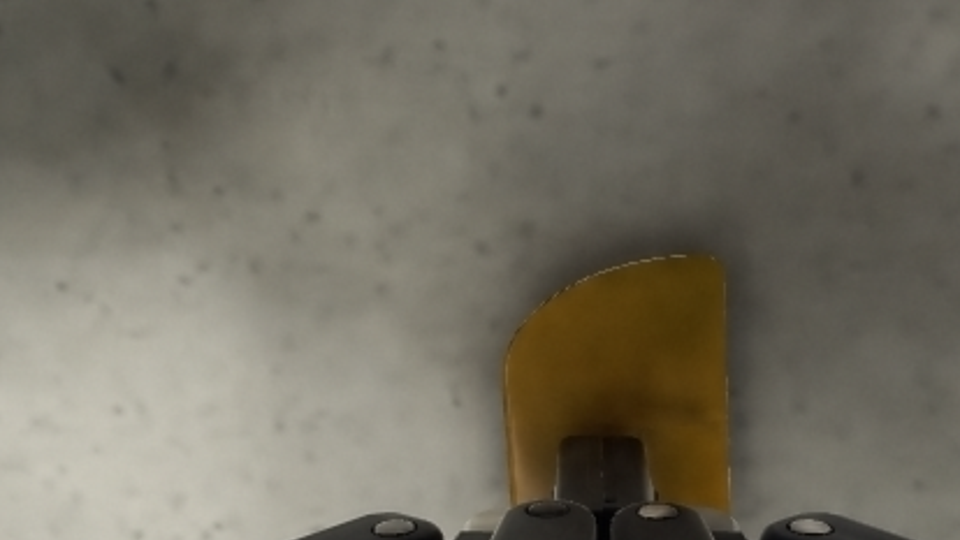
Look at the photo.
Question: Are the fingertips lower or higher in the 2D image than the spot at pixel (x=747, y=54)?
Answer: Lower.

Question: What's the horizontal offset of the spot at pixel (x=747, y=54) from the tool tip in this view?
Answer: Right: 24 millimeters.

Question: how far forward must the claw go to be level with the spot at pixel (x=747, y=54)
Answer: Approximately 9 millimeters.

